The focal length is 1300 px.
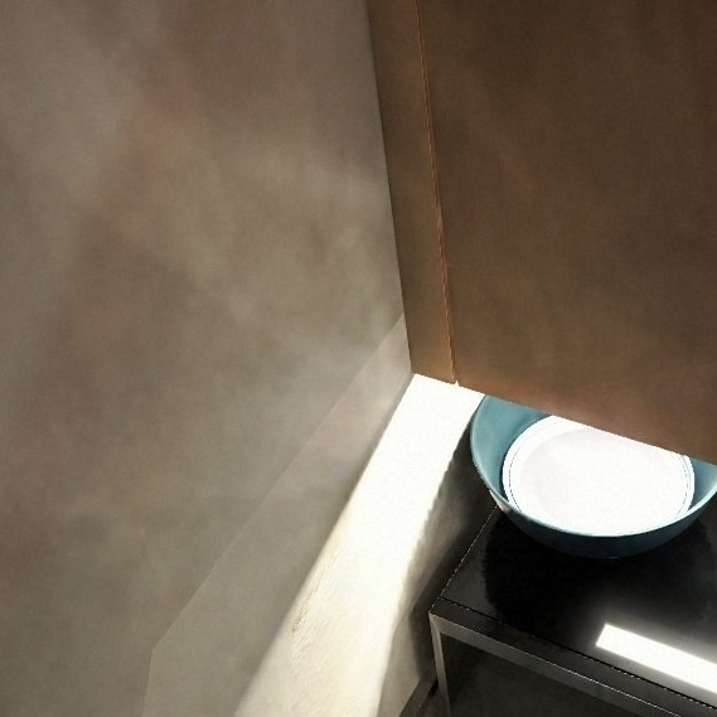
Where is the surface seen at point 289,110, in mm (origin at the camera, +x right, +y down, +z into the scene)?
(-52, -188, 985)

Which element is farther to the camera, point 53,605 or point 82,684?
point 82,684

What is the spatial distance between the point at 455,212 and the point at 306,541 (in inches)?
13.30

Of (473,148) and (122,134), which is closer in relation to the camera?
(122,134)

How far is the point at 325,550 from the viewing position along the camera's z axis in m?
1.267

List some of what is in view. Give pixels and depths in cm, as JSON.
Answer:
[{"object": "teal bowl", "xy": [495, 435], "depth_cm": 156.7}]

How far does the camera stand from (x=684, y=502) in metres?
1.497

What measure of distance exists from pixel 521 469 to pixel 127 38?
901mm

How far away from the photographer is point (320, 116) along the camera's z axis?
3.377 ft

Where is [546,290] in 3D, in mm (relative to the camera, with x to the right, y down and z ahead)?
(167, -61, 1159)

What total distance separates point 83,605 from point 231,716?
310mm

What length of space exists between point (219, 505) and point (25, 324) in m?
0.318

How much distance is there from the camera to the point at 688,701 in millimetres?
1368

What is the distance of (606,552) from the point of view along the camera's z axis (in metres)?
1.418

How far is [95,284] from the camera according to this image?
0.836m

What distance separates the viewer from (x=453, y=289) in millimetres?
1219

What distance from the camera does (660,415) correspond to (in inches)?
46.89

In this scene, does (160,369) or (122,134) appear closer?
(122,134)
